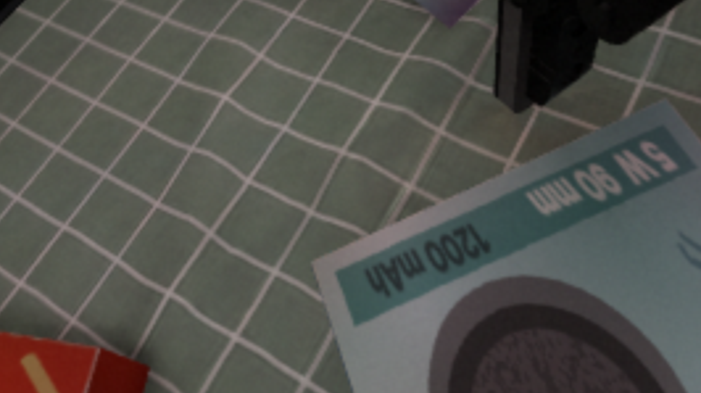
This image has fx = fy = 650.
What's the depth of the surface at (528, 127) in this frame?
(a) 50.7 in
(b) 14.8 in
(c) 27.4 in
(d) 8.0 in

(b)

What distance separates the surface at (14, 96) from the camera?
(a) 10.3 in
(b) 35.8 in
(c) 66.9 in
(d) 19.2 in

(d)

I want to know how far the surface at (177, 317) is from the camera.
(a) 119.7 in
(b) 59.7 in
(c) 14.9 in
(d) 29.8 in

(c)

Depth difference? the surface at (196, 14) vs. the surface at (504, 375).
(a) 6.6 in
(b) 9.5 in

(b)

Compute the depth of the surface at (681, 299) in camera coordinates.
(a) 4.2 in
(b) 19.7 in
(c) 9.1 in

(c)

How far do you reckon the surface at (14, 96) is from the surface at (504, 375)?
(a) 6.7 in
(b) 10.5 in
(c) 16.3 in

(c)

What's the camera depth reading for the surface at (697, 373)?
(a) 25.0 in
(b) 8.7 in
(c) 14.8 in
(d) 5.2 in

(b)

